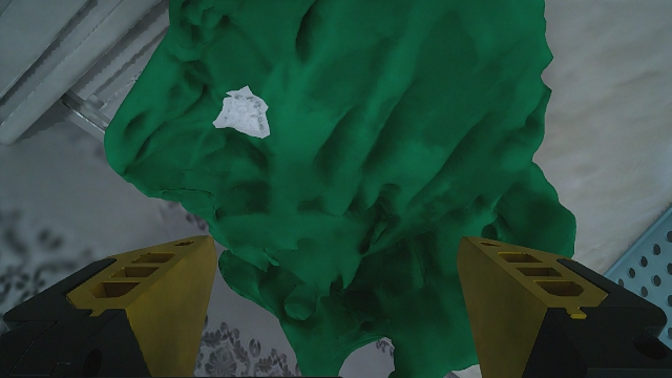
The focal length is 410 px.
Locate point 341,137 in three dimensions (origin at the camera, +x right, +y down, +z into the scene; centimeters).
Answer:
(0.3, -2.7, 21.4)

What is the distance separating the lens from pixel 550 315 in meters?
0.092

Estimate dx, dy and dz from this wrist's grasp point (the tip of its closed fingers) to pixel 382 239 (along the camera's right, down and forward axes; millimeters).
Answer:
(26, 7, 80)

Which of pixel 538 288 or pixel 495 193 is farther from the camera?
pixel 495 193

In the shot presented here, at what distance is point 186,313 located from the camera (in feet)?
0.422

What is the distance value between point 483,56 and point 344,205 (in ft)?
0.353

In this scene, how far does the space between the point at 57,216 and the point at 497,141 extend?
0.264 metres

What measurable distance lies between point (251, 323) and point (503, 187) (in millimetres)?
246

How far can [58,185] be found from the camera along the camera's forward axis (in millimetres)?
268

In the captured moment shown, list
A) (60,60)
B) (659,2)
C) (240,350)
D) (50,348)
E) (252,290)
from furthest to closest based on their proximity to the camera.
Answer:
(240,350) > (252,290) > (60,60) > (659,2) > (50,348)

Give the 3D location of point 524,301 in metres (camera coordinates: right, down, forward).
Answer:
(0.048, 0.029, 0.105)

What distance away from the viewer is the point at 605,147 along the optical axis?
0.244 metres

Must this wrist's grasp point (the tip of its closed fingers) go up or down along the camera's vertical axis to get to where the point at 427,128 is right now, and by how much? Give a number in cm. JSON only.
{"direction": "up", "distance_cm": 5.1}

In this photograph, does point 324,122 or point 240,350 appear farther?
point 240,350

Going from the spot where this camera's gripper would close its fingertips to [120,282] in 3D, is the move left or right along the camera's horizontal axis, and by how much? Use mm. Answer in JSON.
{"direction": "left", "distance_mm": 57}

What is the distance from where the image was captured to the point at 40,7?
191 mm

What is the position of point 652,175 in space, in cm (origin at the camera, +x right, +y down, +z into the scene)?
(19.9, -0.8, 26.0)

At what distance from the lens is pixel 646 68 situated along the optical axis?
20.8 cm

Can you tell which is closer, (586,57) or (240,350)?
(586,57)

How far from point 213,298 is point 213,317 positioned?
15mm

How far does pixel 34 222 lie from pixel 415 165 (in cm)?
22.6

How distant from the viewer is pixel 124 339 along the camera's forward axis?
0.093 metres

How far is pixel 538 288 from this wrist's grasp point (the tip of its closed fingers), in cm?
7.3

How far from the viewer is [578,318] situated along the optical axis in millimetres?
90

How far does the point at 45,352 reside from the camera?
77 millimetres

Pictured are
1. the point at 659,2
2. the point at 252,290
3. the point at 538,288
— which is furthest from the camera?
the point at 252,290

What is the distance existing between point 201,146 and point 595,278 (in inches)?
6.98
